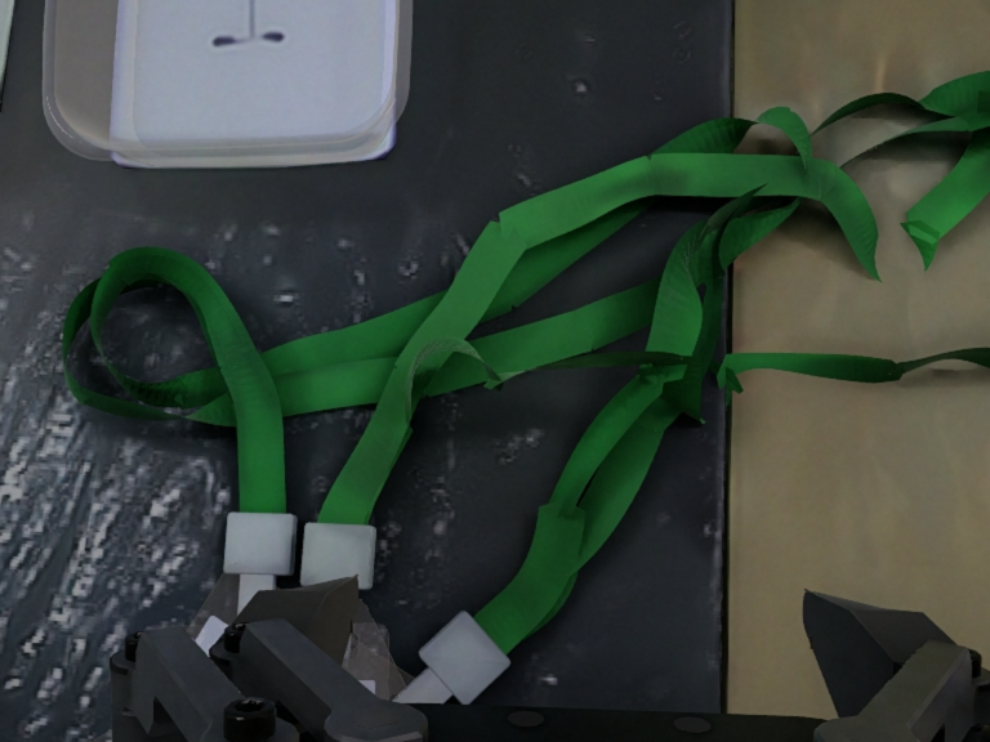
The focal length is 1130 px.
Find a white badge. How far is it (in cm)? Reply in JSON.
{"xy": [450, 666], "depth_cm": 33.0}
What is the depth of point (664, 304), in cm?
34.4
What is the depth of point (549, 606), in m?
0.344
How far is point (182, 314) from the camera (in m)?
0.374
